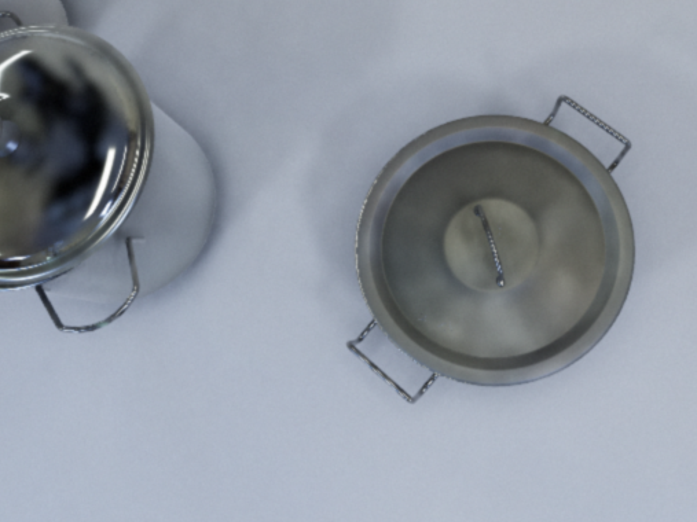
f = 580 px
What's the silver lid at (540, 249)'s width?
10.0 centimeters
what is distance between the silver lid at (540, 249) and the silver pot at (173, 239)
14.4 centimeters
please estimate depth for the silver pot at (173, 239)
23.5 centimeters
